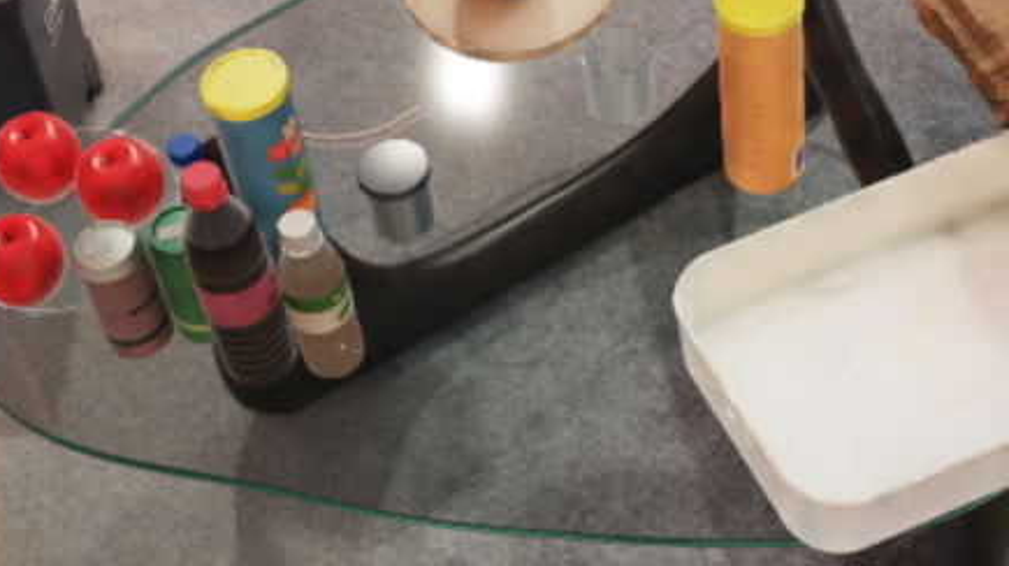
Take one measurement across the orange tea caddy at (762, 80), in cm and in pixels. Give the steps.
Physical size ≈ 6.4 cm
Edges: (719, 80), (802, 80)
Size in pixels = 802 - 719 = 83 px
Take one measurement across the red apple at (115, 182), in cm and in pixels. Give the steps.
Physical size ≈ 7.4 cm
Edges: (74, 182), (164, 182)
Size in pixels = 164 - 74 = 90 px
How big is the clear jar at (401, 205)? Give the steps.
Physical size ≈ 8.9 cm
Edges: (385, 139), (411, 243)
Size in pixels = √((411 - 385)² + (243 - 139)²) = 107 px
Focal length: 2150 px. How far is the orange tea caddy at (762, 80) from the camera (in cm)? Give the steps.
Distance = focal length × physical size / size in pixels = 2150 × 6.4 / 83 = 165.8 cm
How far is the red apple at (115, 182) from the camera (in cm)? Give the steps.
Distance = focal length × physical size / size in pixels = 2150 × 7.4 / 90 = 176.8 cm
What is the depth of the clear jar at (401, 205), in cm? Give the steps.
Distance = focal length × physical size / size in pixels = 2150 × 8.9 / 107 = 178.8 cm
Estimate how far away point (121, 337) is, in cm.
172.6
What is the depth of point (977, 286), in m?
1.677
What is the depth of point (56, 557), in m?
2.111
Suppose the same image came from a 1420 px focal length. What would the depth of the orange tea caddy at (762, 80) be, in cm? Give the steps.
Distance = focal length × physical size / size in pixels = 1420 × 6.4 / 83 = 109.5 cm
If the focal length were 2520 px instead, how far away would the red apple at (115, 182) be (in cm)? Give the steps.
Distance = focal length × physical size / size in pixels = 2520 × 7.4 / 90 = 207.2 cm
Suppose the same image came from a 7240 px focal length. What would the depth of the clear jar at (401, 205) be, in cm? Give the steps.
Distance = focal length × physical size / size in pixels = 7240 × 8.9 / 107 = 602.2 cm
